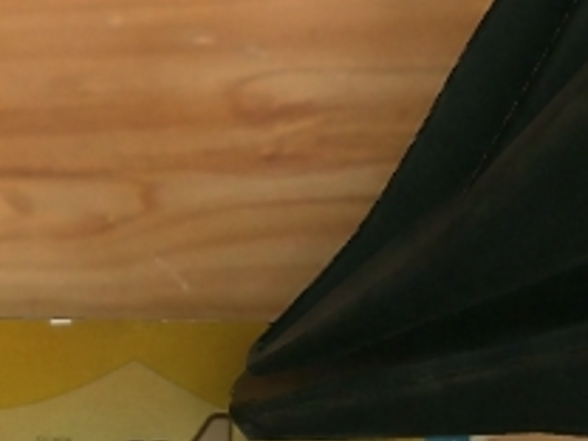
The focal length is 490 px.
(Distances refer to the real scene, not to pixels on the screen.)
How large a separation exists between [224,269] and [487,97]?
0.048 metres

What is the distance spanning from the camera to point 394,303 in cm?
5.3

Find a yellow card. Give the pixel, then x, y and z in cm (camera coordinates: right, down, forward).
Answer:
[57,425], at (-4.1, 3.6, 7.4)

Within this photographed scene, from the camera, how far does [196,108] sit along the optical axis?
94mm

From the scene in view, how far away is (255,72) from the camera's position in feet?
0.320

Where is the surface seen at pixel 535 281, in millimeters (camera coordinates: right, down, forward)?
(18, 5, 46)

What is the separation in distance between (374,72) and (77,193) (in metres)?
0.061

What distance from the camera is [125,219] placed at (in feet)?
0.287

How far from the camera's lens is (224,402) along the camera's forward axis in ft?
0.271

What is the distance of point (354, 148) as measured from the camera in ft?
0.331

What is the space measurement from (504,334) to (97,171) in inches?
2.79

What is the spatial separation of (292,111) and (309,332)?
0.050 meters

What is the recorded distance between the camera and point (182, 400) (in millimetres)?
81

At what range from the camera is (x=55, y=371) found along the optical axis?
0.075 metres

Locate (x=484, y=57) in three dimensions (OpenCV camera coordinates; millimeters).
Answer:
(24, -22, 81)
